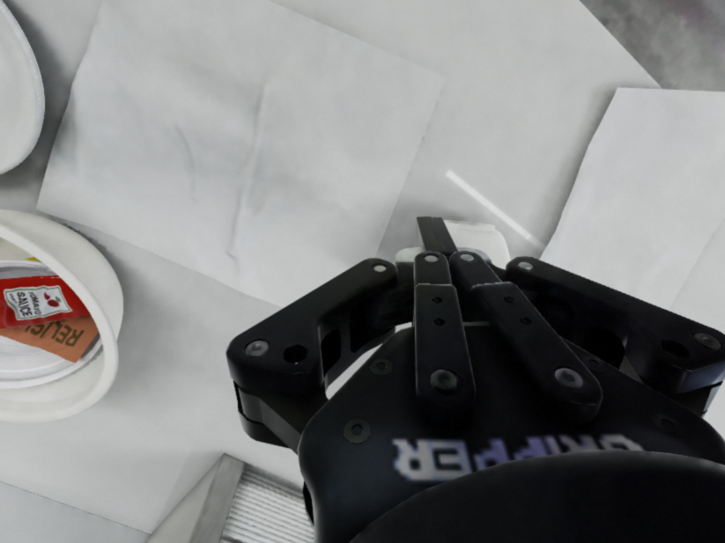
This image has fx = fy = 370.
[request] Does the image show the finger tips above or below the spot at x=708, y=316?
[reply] above
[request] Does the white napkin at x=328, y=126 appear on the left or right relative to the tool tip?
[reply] left
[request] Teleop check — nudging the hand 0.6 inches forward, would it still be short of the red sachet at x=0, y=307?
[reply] yes
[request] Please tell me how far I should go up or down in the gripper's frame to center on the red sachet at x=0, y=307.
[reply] down 2.4 inches
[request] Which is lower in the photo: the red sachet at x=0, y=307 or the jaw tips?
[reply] the red sachet at x=0, y=307
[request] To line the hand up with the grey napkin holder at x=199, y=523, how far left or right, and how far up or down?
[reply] left 6.3 inches, down 9.7 inches
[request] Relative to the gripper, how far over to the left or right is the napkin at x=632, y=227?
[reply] right 5.7 inches
